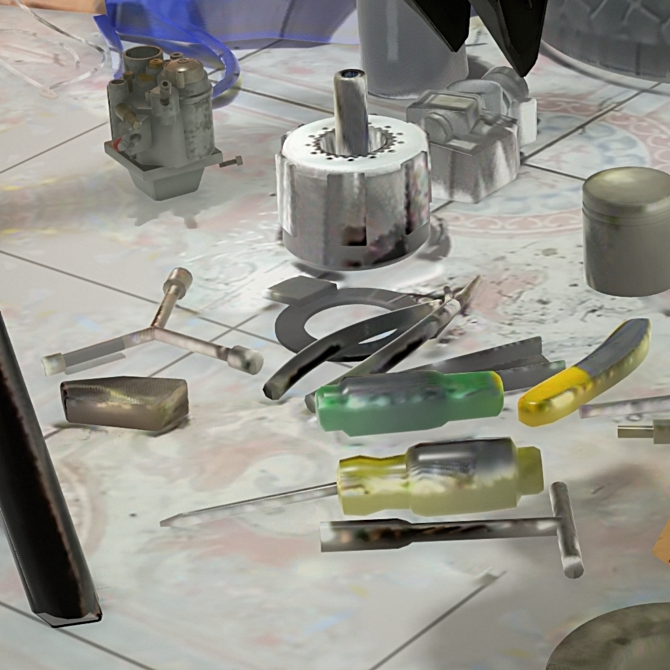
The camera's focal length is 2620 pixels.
Prompt: distance from camera to the silver cylindrical machine component near (373, 209), in feet? Answer in a sentence.
Response: The camera is separated from the silver cylindrical machine component near (373, 209) by 5.3 feet.

Prompt: Tell me the distance between the camera and the small dark brown block near (120, 393). (in feet) Answer in a sentence.
Response: The camera depth at the small dark brown block near (120, 393) is 4.8 feet.

Prompt: Distance of the grey carburetor near (159, 143) from the lens, in feet? Answer in a sentence.
Response: The camera's distance to the grey carburetor near (159, 143) comes out to 5.6 feet.

